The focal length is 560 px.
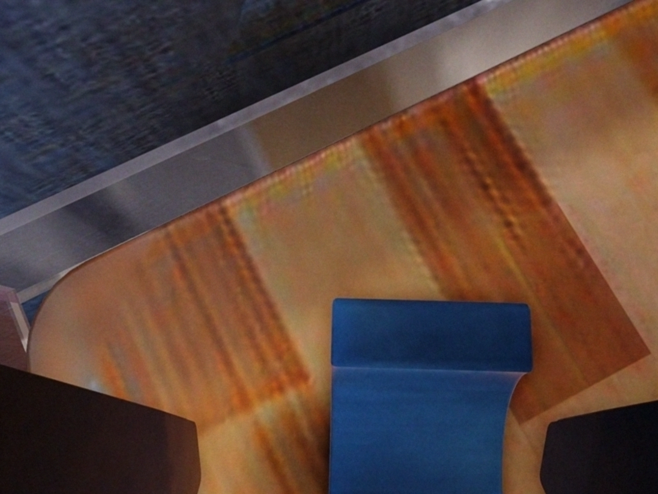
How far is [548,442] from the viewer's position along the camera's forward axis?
0.09 m

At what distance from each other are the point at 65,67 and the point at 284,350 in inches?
4.10

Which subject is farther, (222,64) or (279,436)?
(222,64)

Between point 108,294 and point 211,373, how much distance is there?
0.03 metres

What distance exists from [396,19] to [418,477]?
0.17 m

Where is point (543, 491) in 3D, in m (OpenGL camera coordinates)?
(0.040, -0.046, -0.104)

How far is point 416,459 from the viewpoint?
9.6 cm

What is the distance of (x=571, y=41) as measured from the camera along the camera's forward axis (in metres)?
0.12

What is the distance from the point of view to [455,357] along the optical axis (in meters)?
0.08

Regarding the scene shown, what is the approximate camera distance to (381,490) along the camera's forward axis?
95mm

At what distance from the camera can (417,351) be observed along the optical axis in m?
0.08

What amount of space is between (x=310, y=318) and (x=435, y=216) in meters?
0.03

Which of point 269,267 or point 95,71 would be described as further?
point 95,71

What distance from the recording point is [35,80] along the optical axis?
153 millimetres

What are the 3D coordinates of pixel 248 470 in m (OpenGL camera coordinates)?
(-0.015, -0.042, -0.106)

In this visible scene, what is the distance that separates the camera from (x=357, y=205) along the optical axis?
0.384 feet

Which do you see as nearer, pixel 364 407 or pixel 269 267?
pixel 364 407
